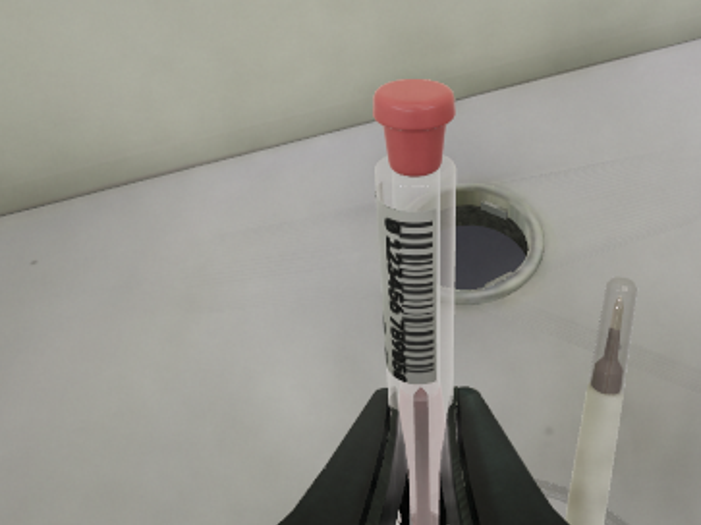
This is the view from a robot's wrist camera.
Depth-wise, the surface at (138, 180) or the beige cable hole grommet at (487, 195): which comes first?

The beige cable hole grommet at (487, 195).

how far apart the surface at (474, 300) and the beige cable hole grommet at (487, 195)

Approximately 0.060 m.

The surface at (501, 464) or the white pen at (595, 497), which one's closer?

The surface at (501, 464).

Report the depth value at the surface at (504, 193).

Approximately 0.278 m.

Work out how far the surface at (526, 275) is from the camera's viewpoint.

Approximately 0.249 m.

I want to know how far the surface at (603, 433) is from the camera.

Approximately 0.108 m.

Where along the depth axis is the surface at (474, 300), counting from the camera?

Approximately 0.247 m.

